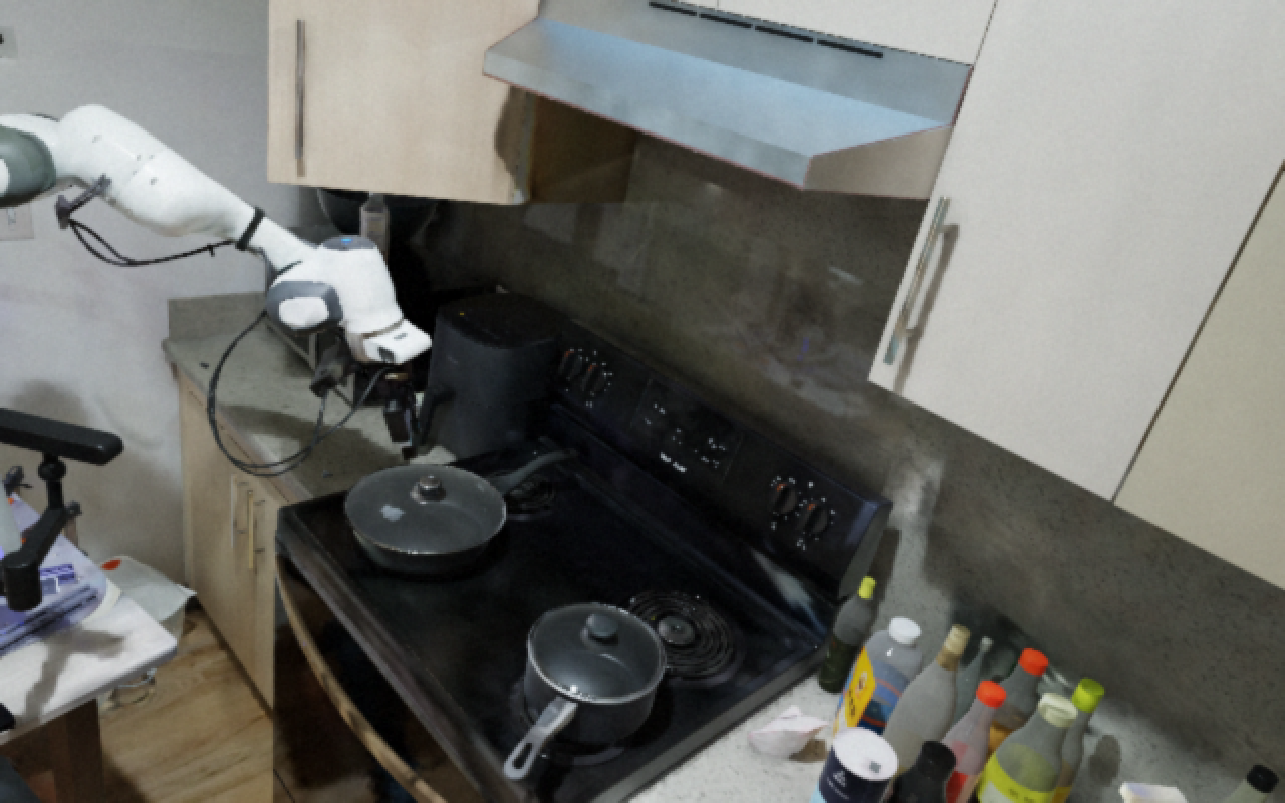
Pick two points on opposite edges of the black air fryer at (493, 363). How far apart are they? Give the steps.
True span ≈ 24.9 cm
Edge pixels: (432, 356), (547, 370)
Span in pixels = √((547 - 432)² + (370 - 356)²) = 116 px
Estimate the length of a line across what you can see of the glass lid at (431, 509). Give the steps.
True span ≈ 26.2 cm
Edge pixels: (343, 509), (505, 509)
Span in pixels = 505 - 343 = 162 px
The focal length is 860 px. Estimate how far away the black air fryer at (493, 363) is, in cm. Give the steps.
Depth = focal length · true span / span in pixels = 860 · 24.9 / 116 = 184.6 cm
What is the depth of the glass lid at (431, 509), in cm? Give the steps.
Depth = focal length · true span / span in pixels = 860 · 26.2 / 162 = 139.1 cm
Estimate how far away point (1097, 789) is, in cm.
125.2
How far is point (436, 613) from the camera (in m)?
1.33
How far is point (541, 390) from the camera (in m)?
1.81
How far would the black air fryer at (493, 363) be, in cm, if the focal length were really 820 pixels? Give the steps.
Depth = focal length · true span / span in pixels = 820 · 24.9 / 116 = 176.0 cm
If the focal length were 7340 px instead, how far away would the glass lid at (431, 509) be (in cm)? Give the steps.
Depth = focal length · true span / span in pixels = 7340 · 26.2 / 162 = 1187.1 cm
